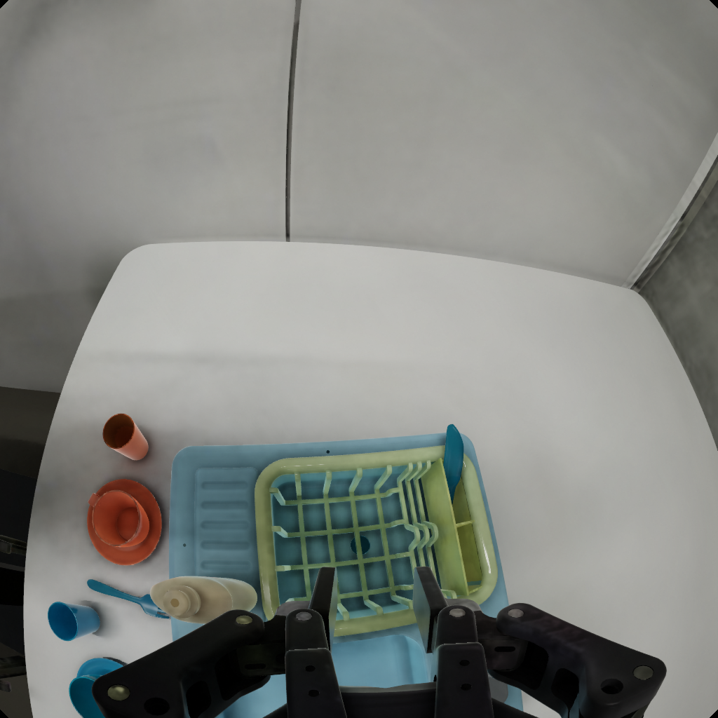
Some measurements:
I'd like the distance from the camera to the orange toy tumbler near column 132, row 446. Around 30 centimeters
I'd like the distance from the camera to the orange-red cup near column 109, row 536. Around 26 centimeters
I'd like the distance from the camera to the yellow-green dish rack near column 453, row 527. Around 25 centimeters
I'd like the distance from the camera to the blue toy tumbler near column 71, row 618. Around 20 centimeters
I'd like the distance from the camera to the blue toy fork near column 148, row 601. Around 24 centimeters
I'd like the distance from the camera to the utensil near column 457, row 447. Around 27 centimeters
